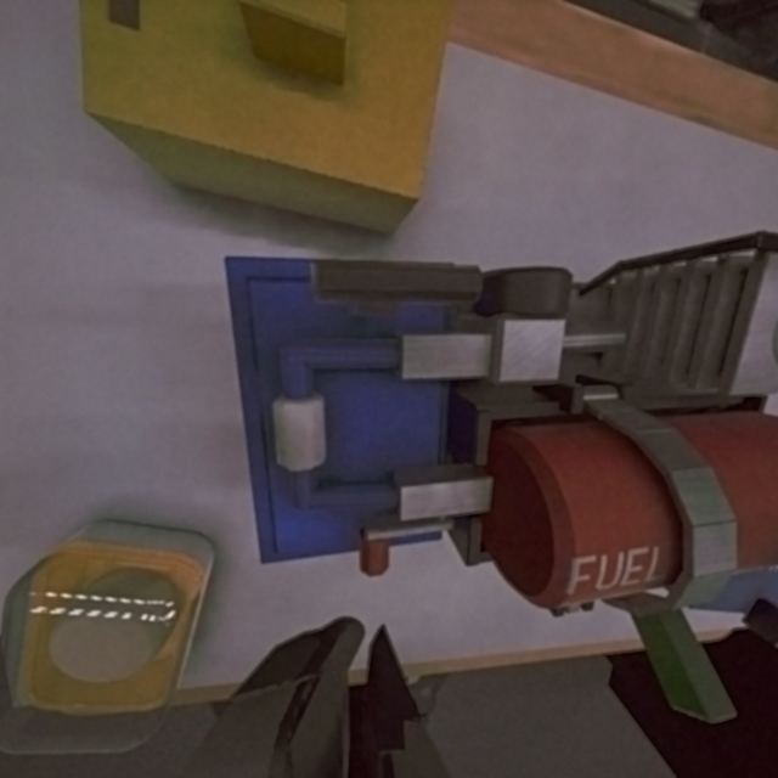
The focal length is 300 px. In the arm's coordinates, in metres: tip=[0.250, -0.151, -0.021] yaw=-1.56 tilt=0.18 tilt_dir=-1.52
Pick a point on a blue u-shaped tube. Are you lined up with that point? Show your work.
Blue u-shaped tube: pixel (300, 417)
Spot straight below the gripper: (355, 540)
Error right in the picture: about -0.019 m
Error up in the picture: about 0.071 m
Picture right, in the arm's axes = (cos(yaw), sin(yaw)) = (cos(-1.56), sin(-1.56)) = (0.011, -1.000)
Picture up, in the arm's axes = (-sin(yaw), cos(yaw)) = (1.000, 0.011)
Move = error right * picture right + error up * picture up = -0.019 * (0.011, -1.000) + 0.071 * (1.000, 0.011) = (0.071, 0.020) m
New position = tip + move = (0.250, -0.151) + (0.071, 0.020) = (0.321, -0.131) m
Length of the move = sqrt(0.071^2 + 0.020^2) = 0.074 m
Lined up (within 0.02 m)? 0.074 >= 0.02, so no
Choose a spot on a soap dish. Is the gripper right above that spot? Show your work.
Soap dish: pixel (170, 551)
Spot straight below the gripper: (355, 540)
Error right in the picture: about -0.120 m
Error up in the picture: about -0.047 m
Picture right, in the arm's axes = (cos(yaw), sin(yaw)) = (cos(-1.56), sin(-1.56)) = (0.011, -1.000)
Picture up, in the arm's axes = (-sin(yaw), cos(yaw)) = (1.000, 0.011)
Move = error right * picture right + error up * picture up = -0.120 * (0.011, -1.000) + (-0.047) * (1.000, 0.011) = (-0.048, 0.119) m
New position = tip + move = (0.250, -0.151) + (-0.048, 0.119) = (0.202, -0.032) m
Length of the move = sqrt((-0.048)^2 + 0.119^2) = 0.128 m
Lined up (within 0.02 m)? 0.128 >= 0.02, so no
